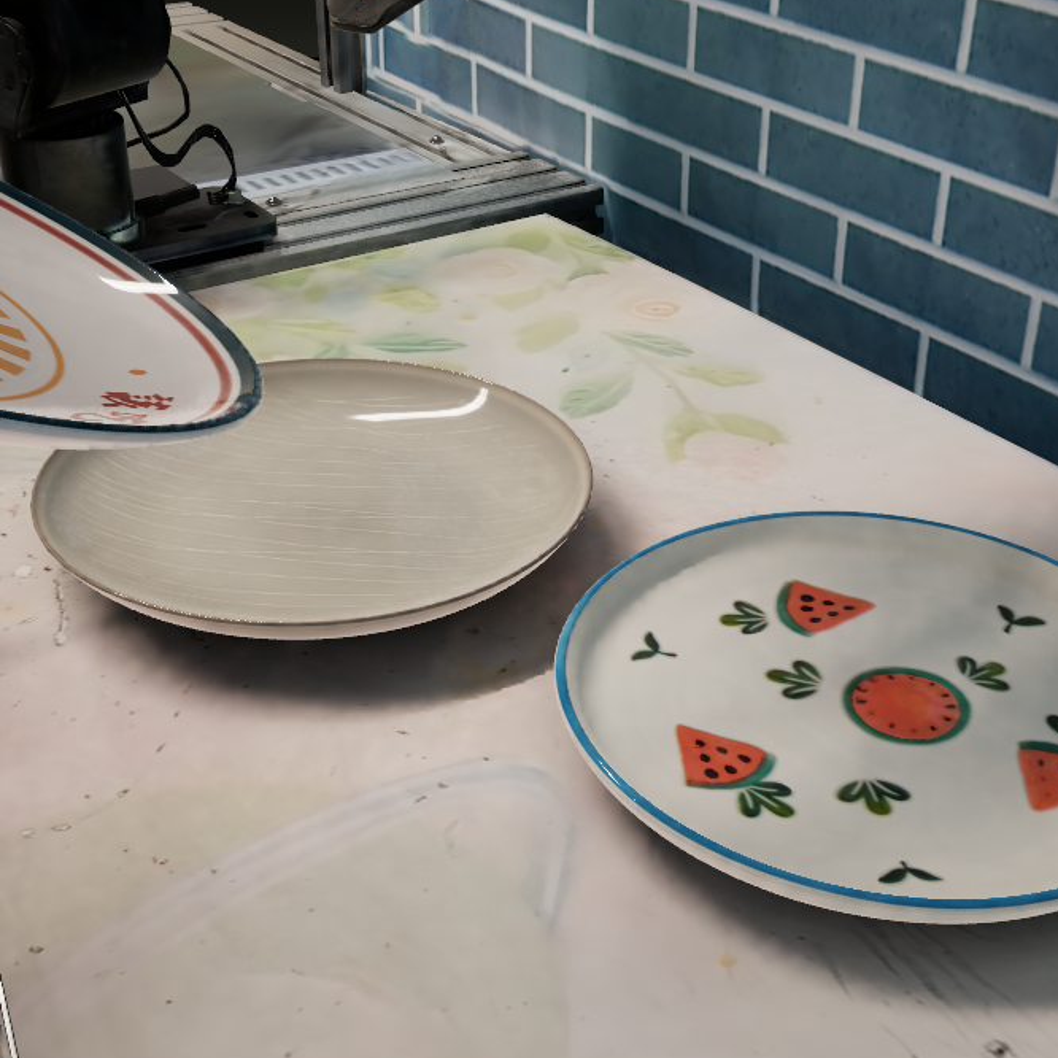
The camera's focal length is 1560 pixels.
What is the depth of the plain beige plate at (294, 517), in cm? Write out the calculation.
Real size ≈ 20.5 cm
Edges: (30, 512), (592, 485)
Size in the image = √((592 - 30)² + (512 - 485)²) = 563 px
Depth = focal length · real size / size in the image = 1560 · 20.5 / 563 = 56.8 cm
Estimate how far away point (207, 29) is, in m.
1.278
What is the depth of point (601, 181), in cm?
95.9
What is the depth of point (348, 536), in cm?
58.2
